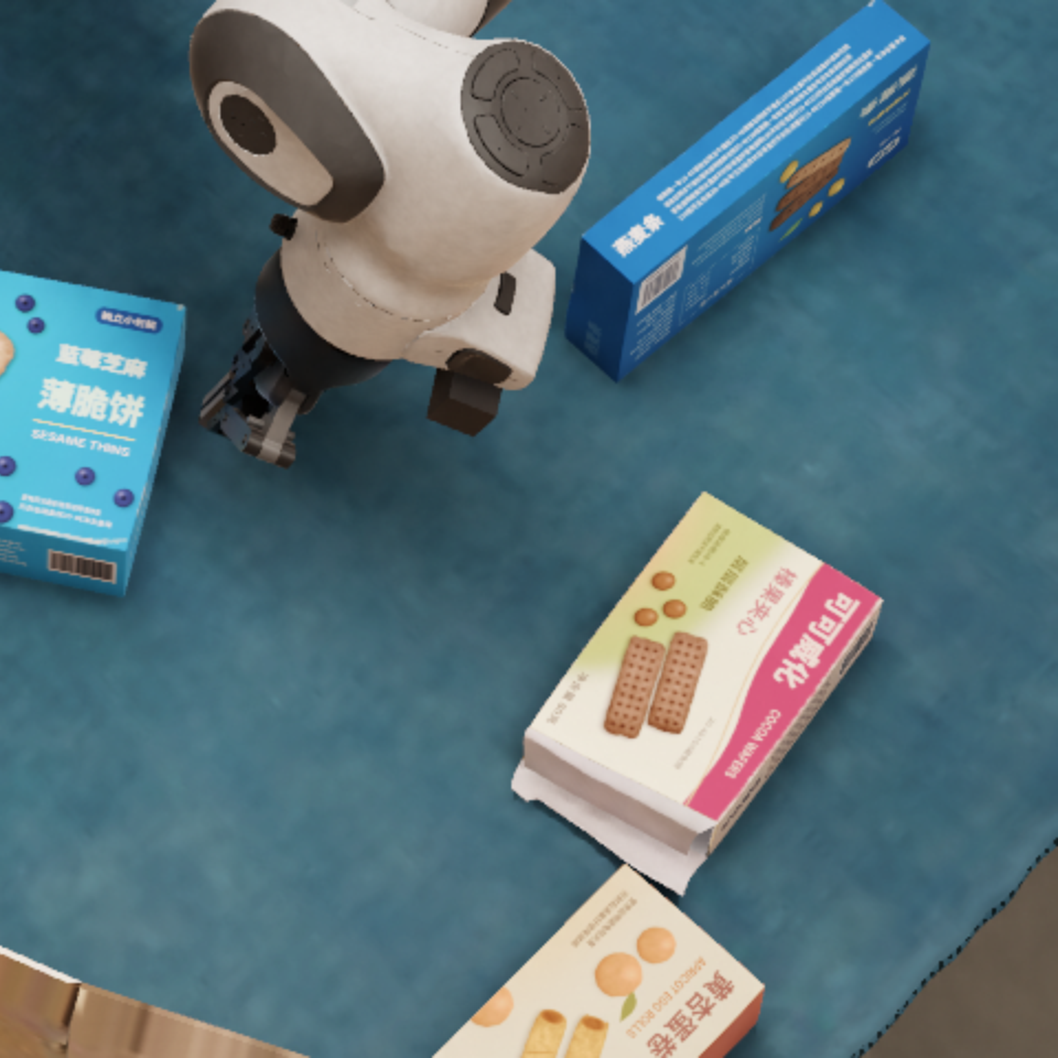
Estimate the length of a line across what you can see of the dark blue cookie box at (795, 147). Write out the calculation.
Physical size: about 23.4 cm
Edges: (565, 336), (928, 39)
Size in pixels = sqrt((928 - 565)^2 + (336 - 39)^2) = 469 px
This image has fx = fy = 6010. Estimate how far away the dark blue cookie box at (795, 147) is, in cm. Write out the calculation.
Depth = focal length * physical size / size in pixels = 6010 * 23.4 / 469 = 299.9 cm
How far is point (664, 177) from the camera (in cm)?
295.4
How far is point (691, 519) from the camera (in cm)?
293.2
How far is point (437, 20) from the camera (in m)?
2.694
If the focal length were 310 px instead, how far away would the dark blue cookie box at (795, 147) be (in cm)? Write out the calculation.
Depth = focal length * physical size / size in pixels = 310 * 23.4 / 469 = 15.5 cm
